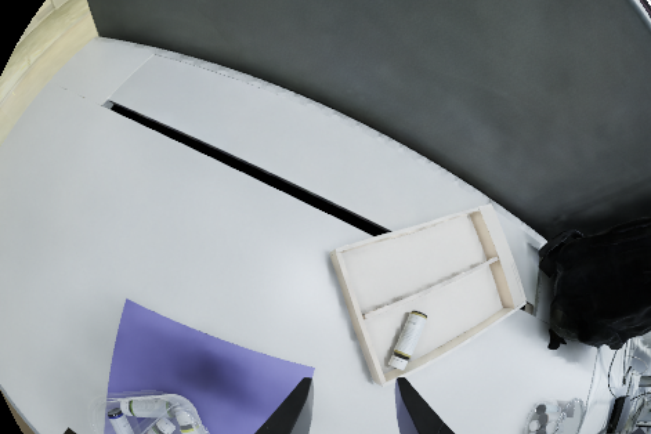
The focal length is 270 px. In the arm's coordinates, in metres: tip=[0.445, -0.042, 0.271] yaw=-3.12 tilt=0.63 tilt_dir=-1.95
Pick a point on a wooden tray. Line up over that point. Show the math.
Wooden tray: pixel (459, 300)
Spot straight below the gripper: (306, 341)
Gap right in the picture ≈ 0.223 m
Gap up in the picture ≈ 0.049 m
Picture right, in the arm's axes = (cos(yaw), sin(yaw)) = (cos(-3.12), sin(-3.12)) = (-1.000, -0.022)
Picture up, in the arm's axes = (-sin(yaw), cos(yaw)) = (0.022, -1.000)
Move = gap right × picture right + gap up × picture up = 0.223 × (-1.000, -0.022) + 0.049 × (0.022, -1.000) = (-0.222, -0.054) m
New position = tip + move = (0.445, -0.042) + (-0.222, -0.054) = (0.223, -0.096) m
Distance to move = √((-0.222)² + (-0.054)²) = 0.228 m
Lined up before the move (within 0.02 m)? 0.228 ≥ 0.02, so no
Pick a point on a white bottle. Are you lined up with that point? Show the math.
White bottle: pixel (408, 339)
Spot straight below the gripper: (306, 341)
Gap right in the picture ≈ 0.122 m
Gap up in the picture ≈ 0.001 m
Picture right, in the arm's axes = (cos(yaw), sin(yaw)) = (cos(-3.12), sin(-3.12)) = (-1.000, -0.022)
Picture up, in the arm's axes = (-sin(yaw), cos(yaw)) = (0.022, -1.000)
Move = gap right × picture right + gap up × picture up = 0.122 × (-1.000, -0.022) + 0.001 × (0.022, -1.000) = (-0.122, -0.004) m
New position = tip + move = (0.445, -0.042) + (-0.122, -0.004) = (0.323, -0.046) m
Distance to move = √((-0.122)² + (-0.004)²) = 0.122 m
Lined up (within 0.02 m)? 0.122 ≥ 0.02, so no
